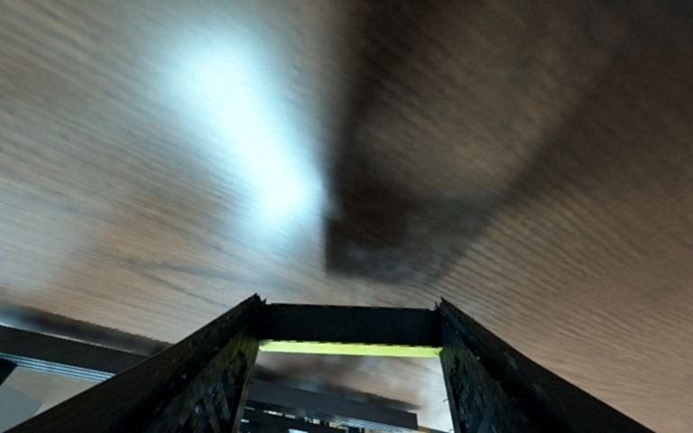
<question>Quick one: the spot at column 615, row 335 or the spot at column 320, row 118, which is farther out from the camera?</question>
<answer>The spot at column 615, row 335.</answer>
<question>What is the distance between the camera and the spot at column 480, row 321? (Unit: cm)</question>
<answer>17.3 cm.</answer>
<question>What depth would a depth sensor at the camera report for the spot at column 444, row 403? (Unit: cm)</question>
<answer>34.0 cm.</answer>
<question>Quick one: depth of the spot at column 212, row 45? (Unit: cm)</question>
<answer>7.3 cm.</answer>
<question>distance camera the spot at column 206, row 21
(Unit: cm)</question>
<answer>6.9 cm.</answer>
<question>What's the distance to the spot at column 365, row 330 from the camera position? (Unit: cm)</question>
<answer>8.5 cm.</answer>
